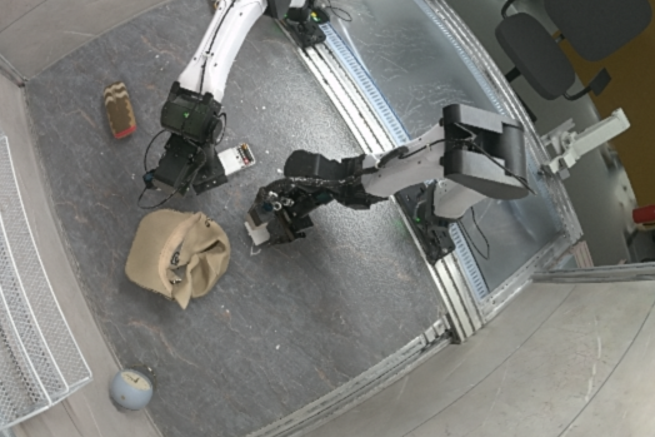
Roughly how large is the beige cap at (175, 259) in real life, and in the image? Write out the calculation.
Actual size ≈ 18.2 cm
Edge pixels: (158, 292), (201, 212)
Size in pixels = √((201 - 158)² + (292 - 212)²) = 91 px
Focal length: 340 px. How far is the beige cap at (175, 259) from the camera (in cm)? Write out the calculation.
Distance from the camera = focal length × actual size / size in pixels = 340 × 18.2 / 91 = 68.0 cm
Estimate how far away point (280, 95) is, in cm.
76.9
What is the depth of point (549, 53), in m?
1.21
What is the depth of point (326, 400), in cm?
72.9
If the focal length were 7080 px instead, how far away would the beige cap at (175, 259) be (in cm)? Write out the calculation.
Distance from the camera = focal length × actual size / size in pixels = 7080 × 18.2 / 91 = 1416.0 cm
